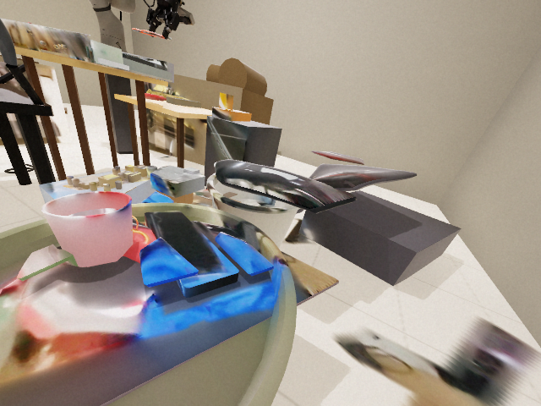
<question>I want to know how far the surface at (25, 114) is from the camera.</question>
<answer>50.1 centimetres</answer>
<question>Is the distance from the camera to the black chair at (34, 144) smaller than the distance from the camera to the surface at (290, 285)? Reply YES or NO.</question>
<answer>NO</answer>
<question>From the camera, how far is the red white cup at (97, 220)?</question>
<answer>27.4 centimetres</answer>
<question>Determine whether the surface at (132, 6) or the orange rectangular box at (224, 106) is closer to the camera.</question>
<answer>the orange rectangular box at (224, 106)</answer>
<question>depth from camera for the small side table at (156, 106)</question>
<answer>75.0 centimetres</answer>
<question>The surface at (207, 167) or the surface at (270, 311): which one is farther away from the camera?</question>
<answer>the surface at (207, 167)</answer>
